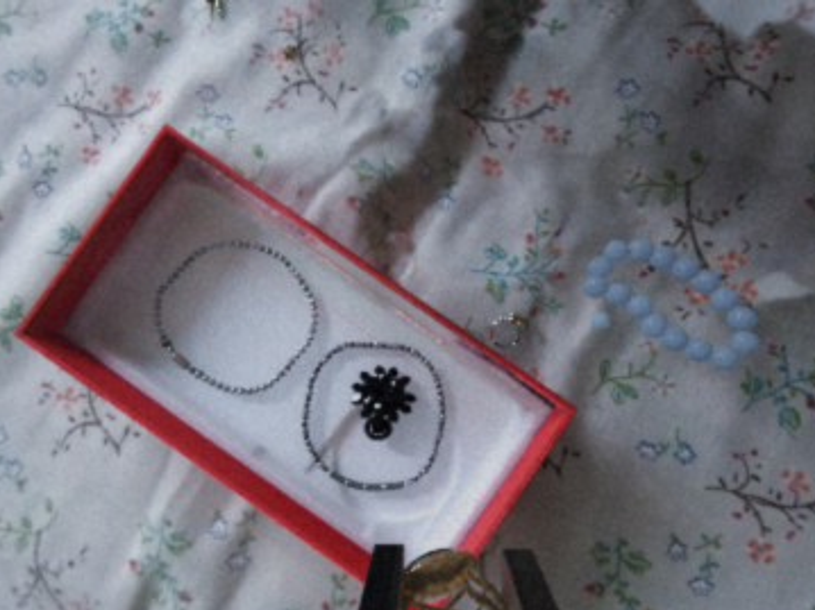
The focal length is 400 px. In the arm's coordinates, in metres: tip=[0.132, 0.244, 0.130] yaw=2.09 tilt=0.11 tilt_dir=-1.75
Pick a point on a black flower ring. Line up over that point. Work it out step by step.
Black flower ring: at (387, 397)
Going straight down, the gripper lands at: (457, 480)
Gap right in the image ≈ -0.027 m
Gap up in the image ≈ 0.035 m
Image right, in the arm's axes = (cos(yaw), sin(yaw)) = (cos(2.09), sin(2.09)) = (-0.496, 0.868)
Image up, in the arm's axes = (-sin(yaw), cos(yaw)) = (-0.868, -0.496)
Move = gap right · image right + gap up · image up = -0.027 · (-0.496, 0.868) + 0.035 · (-0.868, -0.496) = (-0.017, -0.041) m
Goal = tip + move = (0.132, 0.244) + (-0.017, -0.041) = (0.115, 0.203) m
Distance to move = √((-0.017)² + (-0.041)²) = 0.044 m
Lined up already (within 0.02 m)? 0.044 ≥ 0.02, so no
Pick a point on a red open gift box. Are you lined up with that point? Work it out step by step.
Red open gift box: at (241, 311)
Going straight down, the gripper lands at: (457, 480)
Gap right in the image ≈ -0.088 m
Gap up in the image ≈ 0.069 m
Image right, in the arm's axes = (cos(yaw), sin(yaw)) = (cos(2.09), sin(2.09)) = (-0.496, 0.868)
Image up, in the arm's axes = (-sin(yaw), cos(yaw)) = (-0.868, -0.496)
Move = gap right · image right + gap up · image up = -0.088 · (-0.496, 0.868) + 0.069 · (-0.868, -0.496) = (-0.016, -0.111) m
Goal = tip + move = (0.132, 0.244) + (-0.016, -0.111) = (0.116, 0.133) m
Distance to move = √((-0.016)² + (-0.111)²) = 0.112 m
Lined up (within 0.02 m)? 0.112 ≥ 0.02, so no
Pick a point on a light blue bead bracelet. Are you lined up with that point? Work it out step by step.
Light blue bead bracelet: at (677, 339)
Going straight down, the gripper lands at: (457, 480)
Gap right in the image ≈ 0.099 m
Gap up in the image ≈ 0.058 m
Image right, in the arm's axes = (cos(yaw), sin(yaw)) = (cos(2.09), sin(2.09)) = (-0.496, 0.868)
Image up, in the arm's axes = (-sin(yaw), cos(yaw)) = (-0.868, -0.496)
Move = gap right · image right + gap up · image up = 0.099 · (-0.496, 0.868) + 0.058 · (-0.868, -0.496) = (-0.099, 0.057) m
Goal = tip + move = (0.132, 0.244) + (-0.099, 0.057) = (0.033, 0.301) m
Distance to move = √((-0.099)² + 0.057²) = 0.114 m
Lined up (within 0.02 m)? 0.114 ≥ 0.02, so no
